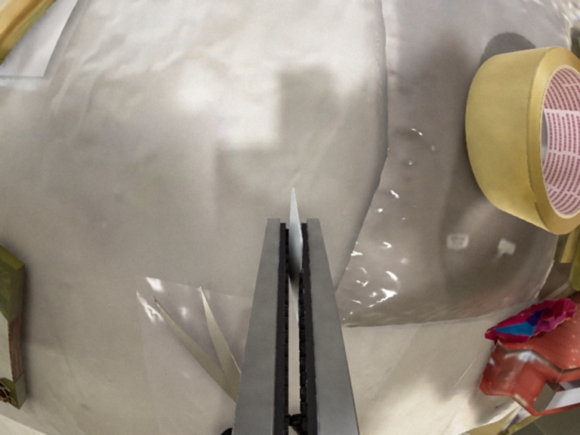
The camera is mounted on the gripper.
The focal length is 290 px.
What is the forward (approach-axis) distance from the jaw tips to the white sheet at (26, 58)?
2.5 in
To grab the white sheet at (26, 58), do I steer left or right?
Left
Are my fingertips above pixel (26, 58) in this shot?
No
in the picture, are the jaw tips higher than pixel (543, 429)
Yes
